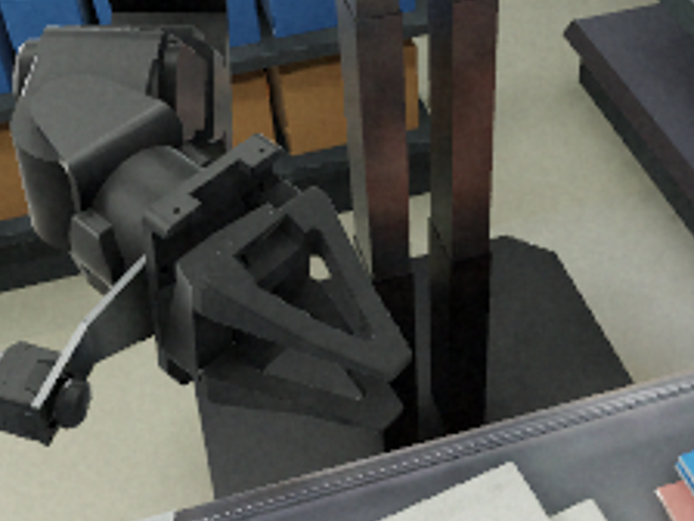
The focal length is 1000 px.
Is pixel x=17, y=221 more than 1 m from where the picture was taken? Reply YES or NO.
YES
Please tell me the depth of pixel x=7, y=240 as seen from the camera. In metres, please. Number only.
1.86
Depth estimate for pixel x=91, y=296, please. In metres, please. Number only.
1.97
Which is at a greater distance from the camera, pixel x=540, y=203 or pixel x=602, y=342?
pixel x=540, y=203
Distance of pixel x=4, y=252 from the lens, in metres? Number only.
1.92
